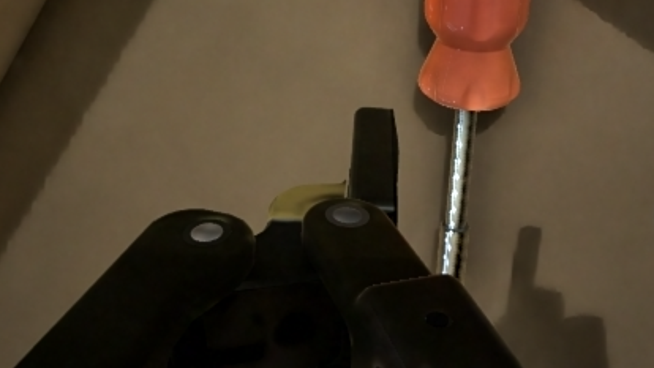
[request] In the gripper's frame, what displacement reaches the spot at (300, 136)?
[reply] Left by 5.7 cm, down by 4.7 cm, forward by 10.7 cm.
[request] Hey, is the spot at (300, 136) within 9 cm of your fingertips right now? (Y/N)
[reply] N.
